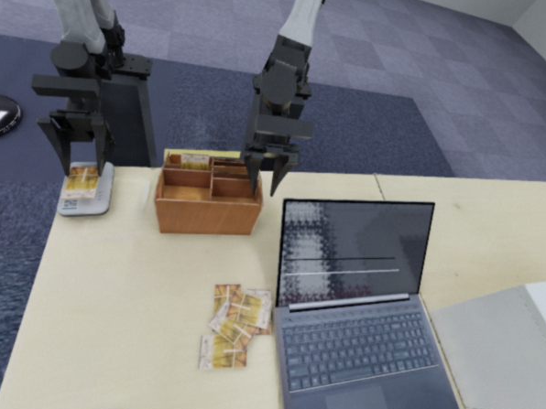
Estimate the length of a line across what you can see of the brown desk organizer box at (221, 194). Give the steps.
Actual span ≈ 20.3 cm
Endpoints: (154, 191), (262, 197)
Apparent span = √((262 - 154)² + (197 - 191)²) = 108 px
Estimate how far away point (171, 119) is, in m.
1.742
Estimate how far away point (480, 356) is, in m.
0.558
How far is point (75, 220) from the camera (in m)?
0.577
